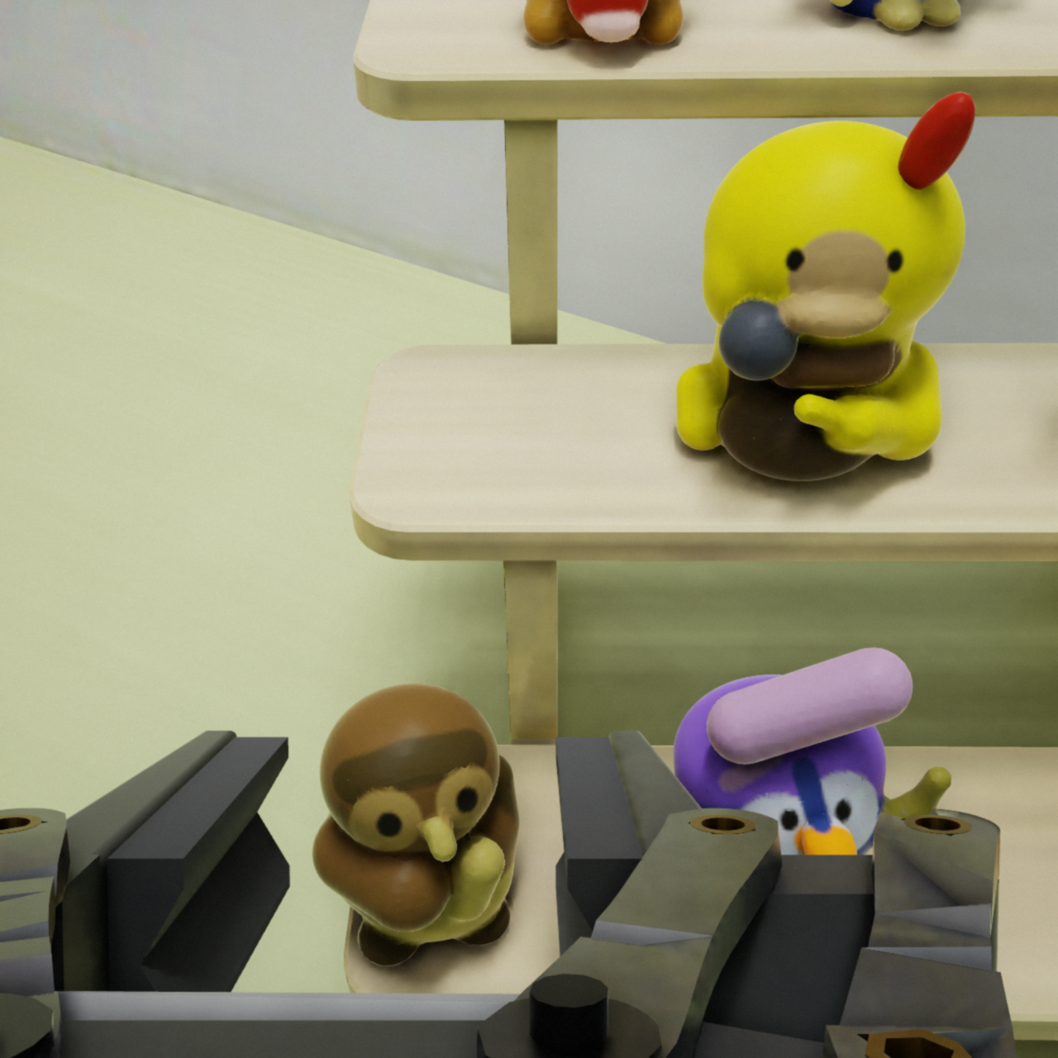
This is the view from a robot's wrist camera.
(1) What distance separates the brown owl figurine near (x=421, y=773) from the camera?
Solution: 17.4cm.
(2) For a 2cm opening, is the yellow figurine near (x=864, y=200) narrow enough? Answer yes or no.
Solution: No.
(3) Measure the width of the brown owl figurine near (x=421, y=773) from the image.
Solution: 3.0cm.
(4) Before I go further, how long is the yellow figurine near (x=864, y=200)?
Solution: 5.4cm.
